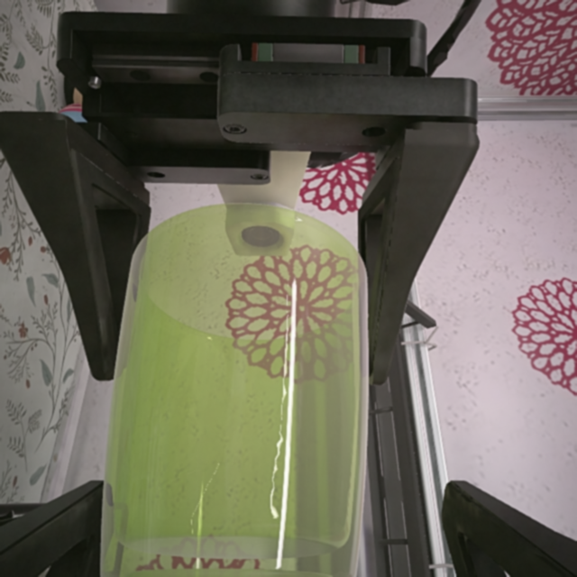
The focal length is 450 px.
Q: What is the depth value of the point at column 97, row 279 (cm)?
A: 13.1 cm
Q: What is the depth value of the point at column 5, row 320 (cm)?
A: 40.1 cm
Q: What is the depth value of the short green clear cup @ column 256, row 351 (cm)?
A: 10.6 cm
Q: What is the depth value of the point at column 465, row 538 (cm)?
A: 11.1 cm
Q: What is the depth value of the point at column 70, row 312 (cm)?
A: 51.9 cm
